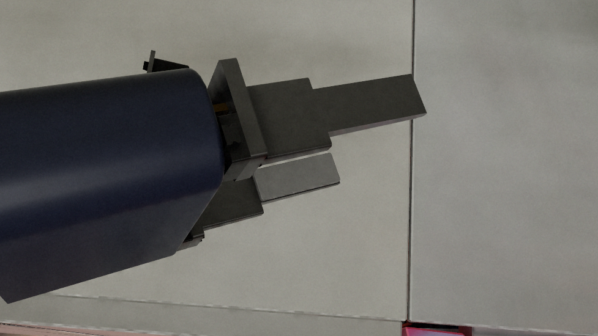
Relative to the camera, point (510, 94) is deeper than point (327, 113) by 31 cm.
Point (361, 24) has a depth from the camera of 57 cm.
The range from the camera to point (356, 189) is 53 cm.
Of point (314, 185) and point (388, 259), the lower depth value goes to point (314, 185).
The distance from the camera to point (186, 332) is 49 cm.
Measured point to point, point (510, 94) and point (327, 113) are 36 cm apart.
